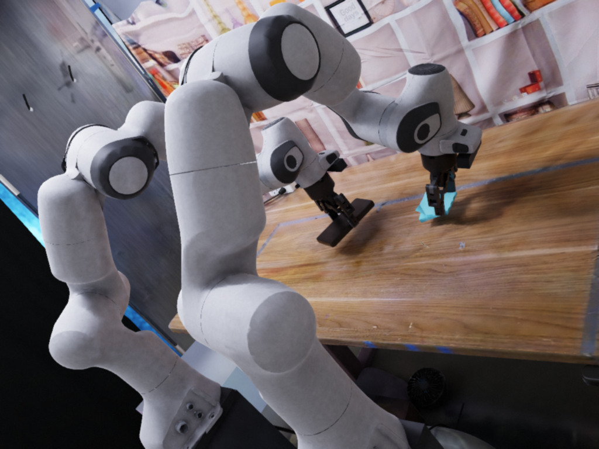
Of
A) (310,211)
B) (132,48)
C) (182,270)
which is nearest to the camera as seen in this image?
(182,270)

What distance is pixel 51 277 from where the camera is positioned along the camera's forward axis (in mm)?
2431

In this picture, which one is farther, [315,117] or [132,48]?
[132,48]

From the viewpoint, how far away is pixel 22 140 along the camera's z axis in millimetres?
2473

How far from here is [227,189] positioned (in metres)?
0.575

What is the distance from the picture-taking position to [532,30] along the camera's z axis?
1175 millimetres

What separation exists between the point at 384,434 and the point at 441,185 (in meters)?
0.567

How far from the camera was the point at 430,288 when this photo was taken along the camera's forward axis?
3.311ft

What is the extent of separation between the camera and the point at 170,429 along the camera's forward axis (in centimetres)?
102.9

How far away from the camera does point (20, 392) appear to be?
7.499ft

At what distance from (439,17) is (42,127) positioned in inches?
83.53

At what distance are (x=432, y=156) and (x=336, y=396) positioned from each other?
0.569m

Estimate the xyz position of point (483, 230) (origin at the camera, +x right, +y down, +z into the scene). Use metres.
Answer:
(0.393, 0.013, 1.050)

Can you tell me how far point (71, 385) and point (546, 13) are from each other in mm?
2470

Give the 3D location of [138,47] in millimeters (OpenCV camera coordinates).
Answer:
(-595, -655, 1816)

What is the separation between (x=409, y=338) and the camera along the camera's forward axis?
935mm

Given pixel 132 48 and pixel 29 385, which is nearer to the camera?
pixel 132 48
